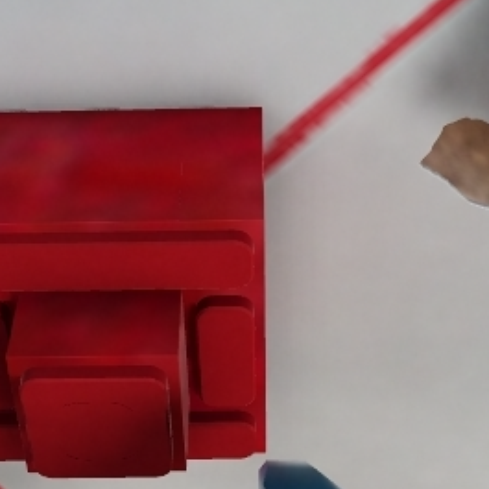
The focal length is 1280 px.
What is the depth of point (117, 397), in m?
0.117
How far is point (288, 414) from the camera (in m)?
0.163
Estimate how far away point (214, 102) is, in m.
0.132
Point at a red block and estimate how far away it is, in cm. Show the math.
Position in the image: (122, 224)
Edge pixels: (91, 111), (98, 477)
Size in the image = sqrt((98 - 91)^2 + (477 - 111)^2) = 366 px
True size: about 3.7 cm
Distance from the camera = focal length * true size / size in the image = 1280 * 3.7 / 366 = 12.9 cm
